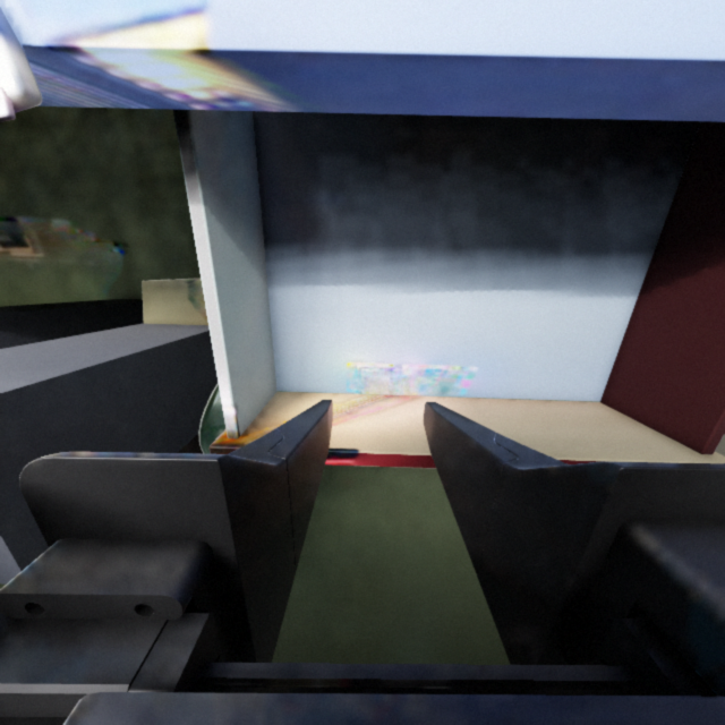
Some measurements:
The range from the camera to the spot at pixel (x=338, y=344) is 27.7 centimeters.
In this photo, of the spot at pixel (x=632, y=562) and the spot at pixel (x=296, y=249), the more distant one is the spot at pixel (x=296, y=249).
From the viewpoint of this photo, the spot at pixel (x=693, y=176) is 21.4 centimeters away.
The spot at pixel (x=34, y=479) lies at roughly 3.4 centimeters from the camera.
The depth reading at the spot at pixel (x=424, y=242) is 24.4 centimeters.
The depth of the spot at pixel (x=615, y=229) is 23.7 centimeters.
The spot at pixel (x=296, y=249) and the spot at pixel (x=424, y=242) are 12.8 centimeters apart.
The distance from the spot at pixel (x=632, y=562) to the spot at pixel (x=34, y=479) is 8.5 centimeters.
